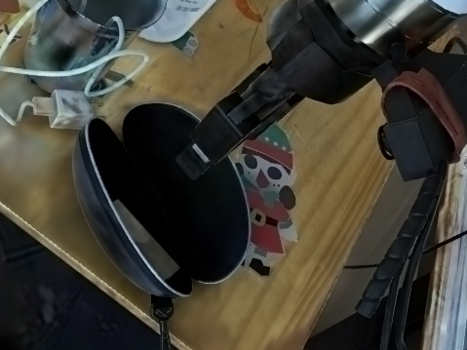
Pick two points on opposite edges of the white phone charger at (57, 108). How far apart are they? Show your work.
True size ≈ 4.7 cm
Opposite edges: (33, 107), (92, 110)
Size in the image = √((92 - 33)² + (110 - 107)²) = 59 px
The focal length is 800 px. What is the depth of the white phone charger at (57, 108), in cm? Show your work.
Depth = focal length × true size / size in the image = 800 × 4.7 / 59 = 63.7 cm
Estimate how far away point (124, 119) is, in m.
0.678
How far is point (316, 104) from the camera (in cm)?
84.0
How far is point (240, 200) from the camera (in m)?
0.674
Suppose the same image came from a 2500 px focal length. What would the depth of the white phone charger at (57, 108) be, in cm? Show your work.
Depth = focal length × true size / size in the image = 2500 × 4.7 / 59 = 199.2 cm
